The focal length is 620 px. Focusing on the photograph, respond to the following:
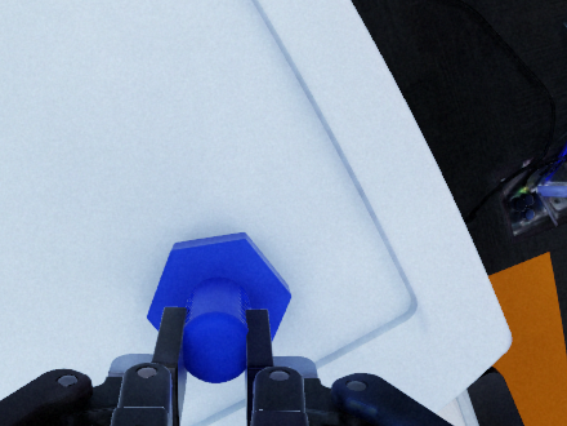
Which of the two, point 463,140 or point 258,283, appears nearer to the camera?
point 258,283

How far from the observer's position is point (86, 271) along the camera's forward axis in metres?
0.223

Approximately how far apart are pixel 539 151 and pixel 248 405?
1276 mm

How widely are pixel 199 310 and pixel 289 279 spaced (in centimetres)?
5.7

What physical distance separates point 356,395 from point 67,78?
0.149 meters

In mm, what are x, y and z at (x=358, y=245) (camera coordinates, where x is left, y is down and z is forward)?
(-28, 12, 231)

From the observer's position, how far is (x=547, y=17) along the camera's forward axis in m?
1.240

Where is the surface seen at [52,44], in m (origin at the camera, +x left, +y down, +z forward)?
(0.082, -0.062, 0.208)

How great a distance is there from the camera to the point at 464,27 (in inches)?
48.43

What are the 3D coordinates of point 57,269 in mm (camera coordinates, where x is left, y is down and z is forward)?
(85, 20, 222)

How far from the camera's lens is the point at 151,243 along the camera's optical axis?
223mm

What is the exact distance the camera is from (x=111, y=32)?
0.209 m

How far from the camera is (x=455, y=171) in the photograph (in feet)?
4.191

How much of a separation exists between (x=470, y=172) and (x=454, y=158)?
0.049 metres

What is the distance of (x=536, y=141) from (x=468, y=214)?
0.747 ft

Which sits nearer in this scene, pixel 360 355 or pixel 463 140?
pixel 360 355

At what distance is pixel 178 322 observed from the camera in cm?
17.8

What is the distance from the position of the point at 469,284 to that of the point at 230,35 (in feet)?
0.421

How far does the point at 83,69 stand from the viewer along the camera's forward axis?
0.210 m

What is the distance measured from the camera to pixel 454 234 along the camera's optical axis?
22.8cm
